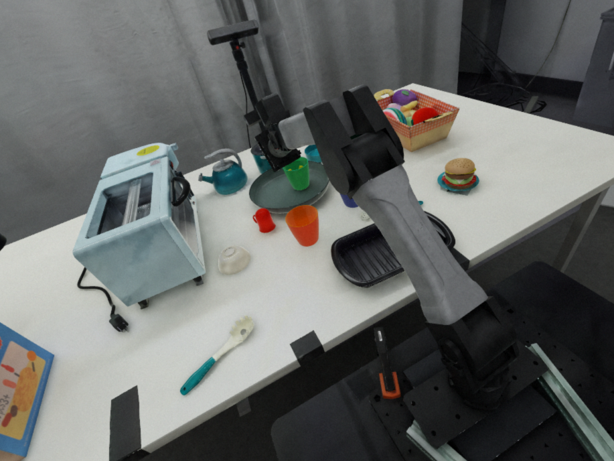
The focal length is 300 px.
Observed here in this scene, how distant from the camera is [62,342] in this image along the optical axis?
0.676 m

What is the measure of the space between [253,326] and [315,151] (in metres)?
0.694

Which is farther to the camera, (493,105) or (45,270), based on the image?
(493,105)

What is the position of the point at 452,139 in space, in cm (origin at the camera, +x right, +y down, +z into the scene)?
(46.8, -29.4, 94.0)

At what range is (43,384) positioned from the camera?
0.596 metres

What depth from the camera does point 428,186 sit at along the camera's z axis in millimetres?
792

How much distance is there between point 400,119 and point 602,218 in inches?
55.36

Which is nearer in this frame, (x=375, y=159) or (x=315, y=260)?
(x=375, y=159)

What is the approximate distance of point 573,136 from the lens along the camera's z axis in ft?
2.672

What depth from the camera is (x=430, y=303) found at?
36.7 centimetres

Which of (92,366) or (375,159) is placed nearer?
(375,159)

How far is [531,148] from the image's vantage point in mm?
815

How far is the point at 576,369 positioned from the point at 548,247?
1.323m

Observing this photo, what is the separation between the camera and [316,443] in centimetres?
45.3

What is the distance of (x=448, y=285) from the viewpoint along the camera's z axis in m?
0.349

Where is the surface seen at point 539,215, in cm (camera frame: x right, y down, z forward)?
(50.7, -3.3, 63.8)

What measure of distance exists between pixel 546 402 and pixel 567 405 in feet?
0.076
